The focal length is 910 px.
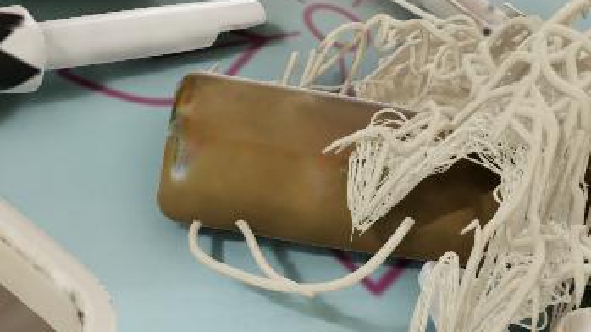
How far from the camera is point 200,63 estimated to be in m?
0.171

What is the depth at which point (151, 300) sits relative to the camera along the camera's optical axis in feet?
0.425

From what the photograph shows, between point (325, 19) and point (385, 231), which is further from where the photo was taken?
point (325, 19)

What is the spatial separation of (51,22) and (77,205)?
3.4 centimetres

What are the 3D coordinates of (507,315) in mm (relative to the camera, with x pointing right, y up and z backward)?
(26, -19, -115)

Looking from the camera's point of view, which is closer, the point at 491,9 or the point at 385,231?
the point at 385,231

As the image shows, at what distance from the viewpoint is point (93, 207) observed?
0.455 feet

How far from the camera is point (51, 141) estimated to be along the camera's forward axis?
146 millimetres

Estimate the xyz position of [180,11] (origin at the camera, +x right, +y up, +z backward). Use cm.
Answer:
(-2.1, 2.8, -16.5)

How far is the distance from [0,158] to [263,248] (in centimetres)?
4.4

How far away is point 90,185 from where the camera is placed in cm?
14.2

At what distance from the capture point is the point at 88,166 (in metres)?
0.144

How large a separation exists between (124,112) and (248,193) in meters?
0.035

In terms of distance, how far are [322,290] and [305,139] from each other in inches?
1.09

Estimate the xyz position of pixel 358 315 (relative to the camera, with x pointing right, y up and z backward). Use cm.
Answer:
(0.9, -2.3, -13.9)

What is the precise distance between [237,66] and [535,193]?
7.0cm

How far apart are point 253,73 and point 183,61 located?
0.044 ft

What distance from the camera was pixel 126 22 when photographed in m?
0.157

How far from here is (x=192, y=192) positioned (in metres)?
0.131

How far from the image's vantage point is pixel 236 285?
136 mm
